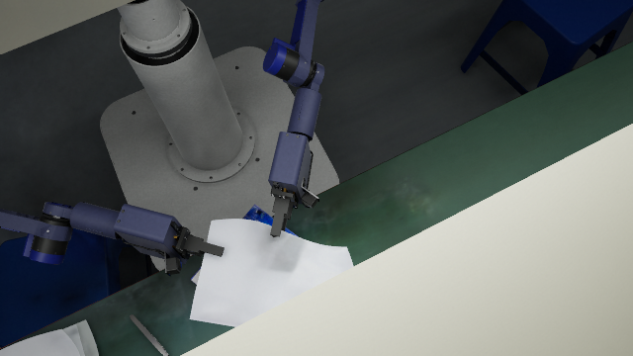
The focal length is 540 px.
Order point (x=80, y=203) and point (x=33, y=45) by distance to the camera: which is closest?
point (x=80, y=203)
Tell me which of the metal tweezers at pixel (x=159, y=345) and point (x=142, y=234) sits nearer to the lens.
point (x=142, y=234)
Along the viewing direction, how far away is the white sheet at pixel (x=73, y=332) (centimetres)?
approximately 99.2 cm
